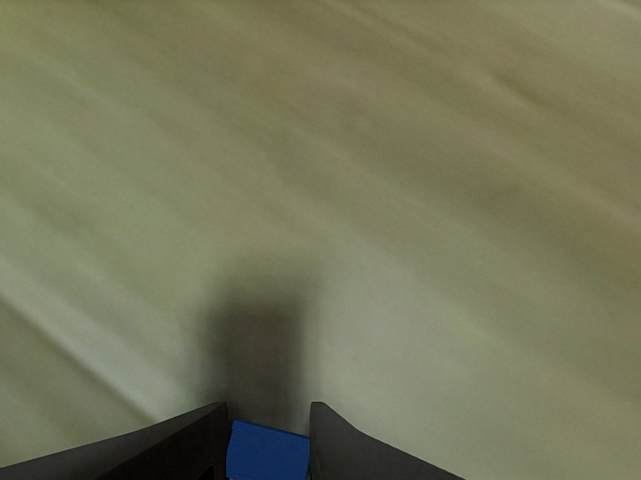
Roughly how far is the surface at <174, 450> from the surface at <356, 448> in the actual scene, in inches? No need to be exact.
roughly 1 in
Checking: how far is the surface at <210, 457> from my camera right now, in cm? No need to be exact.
I'd say 9 cm.
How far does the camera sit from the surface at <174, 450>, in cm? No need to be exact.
I'd say 7 cm.
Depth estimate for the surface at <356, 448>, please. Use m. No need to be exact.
Maybe 0.06 m.
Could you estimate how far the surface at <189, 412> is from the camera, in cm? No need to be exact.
Somewhere near 9 cm.
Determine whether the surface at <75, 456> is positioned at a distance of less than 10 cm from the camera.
Yes.
